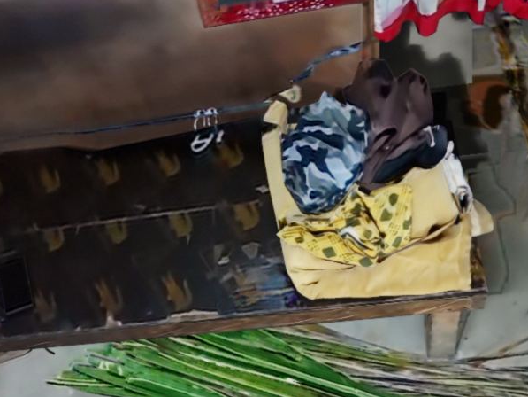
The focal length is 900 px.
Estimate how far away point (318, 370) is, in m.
2.300
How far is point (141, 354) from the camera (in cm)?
238.0
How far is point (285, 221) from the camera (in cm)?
205.8
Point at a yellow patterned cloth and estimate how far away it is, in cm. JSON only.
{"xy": [351, 235], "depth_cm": 189.8}
